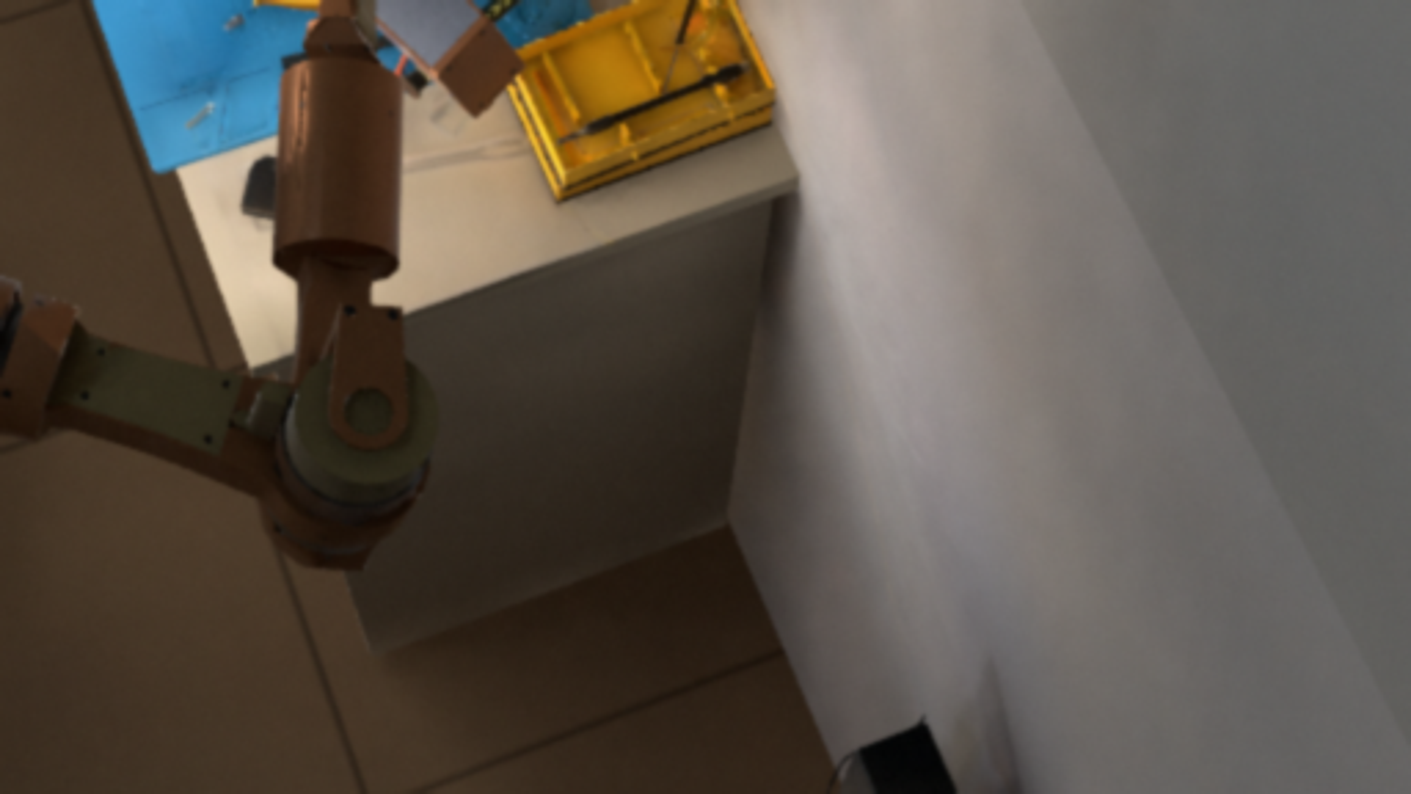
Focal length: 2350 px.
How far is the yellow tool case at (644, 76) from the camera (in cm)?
157.3
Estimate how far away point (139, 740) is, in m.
2.11
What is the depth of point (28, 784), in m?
2.09
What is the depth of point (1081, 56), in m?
0.99
